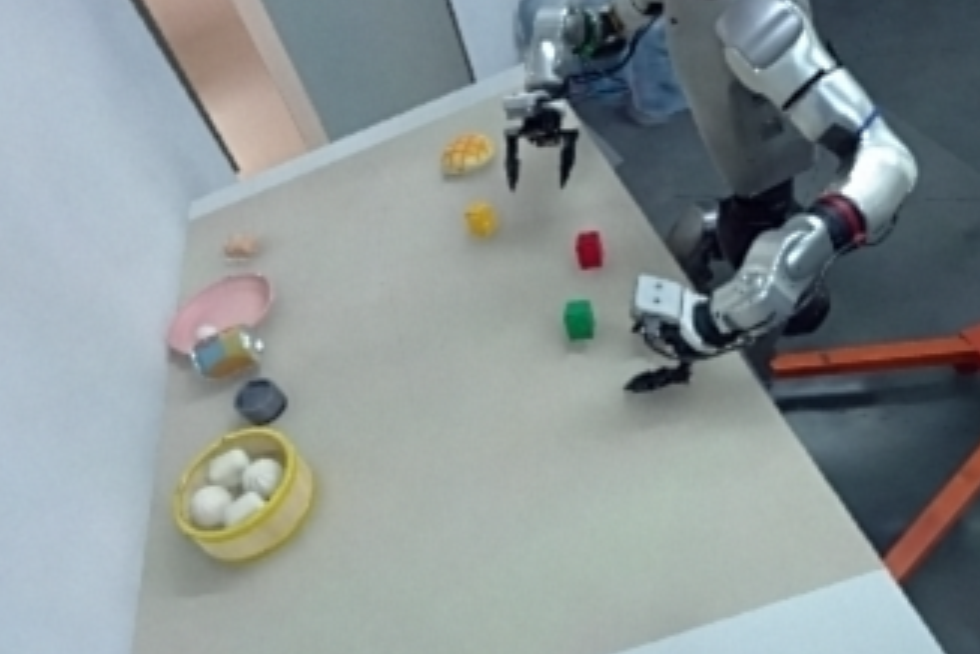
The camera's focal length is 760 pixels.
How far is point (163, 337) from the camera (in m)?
1.284
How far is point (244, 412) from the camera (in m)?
1.065
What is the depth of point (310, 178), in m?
1.537
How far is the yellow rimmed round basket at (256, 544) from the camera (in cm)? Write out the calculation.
Physical size: about 15.5 cm
Edges: (199, 542), (293, 448)
Size in the image = sqrt((293 - 199)^2 + (542 - 448)^2) = 133 px
Depth = focal length * physical size / size in the image = 760 * 15.5 / 133 = 88.6 cm
